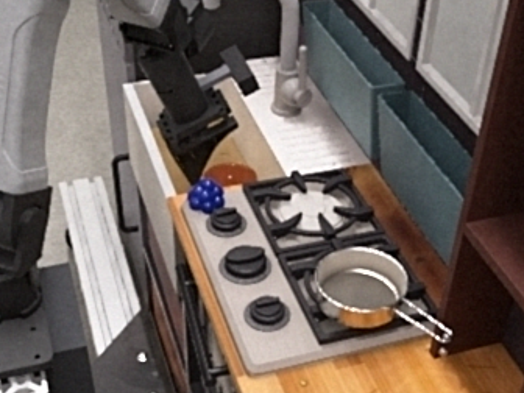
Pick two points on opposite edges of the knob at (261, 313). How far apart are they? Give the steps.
True size ≈ 5.2 cm
Endpoints: (243, 313), (290, 313)
Size in the image = 290 − 243 = 47 px
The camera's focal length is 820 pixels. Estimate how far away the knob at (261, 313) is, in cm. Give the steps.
Distance from the camera = focal length × true size / size in the image = 820 × 5.2 / 47 = 90.7 cm
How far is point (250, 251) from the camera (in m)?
0.96
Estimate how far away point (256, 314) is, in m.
0.90
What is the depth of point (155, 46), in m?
1.02
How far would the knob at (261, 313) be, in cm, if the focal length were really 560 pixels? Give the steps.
Distance from the camera = focal length × true size / size in the image = 560 × 5.2 / 47 = 62.0 cm
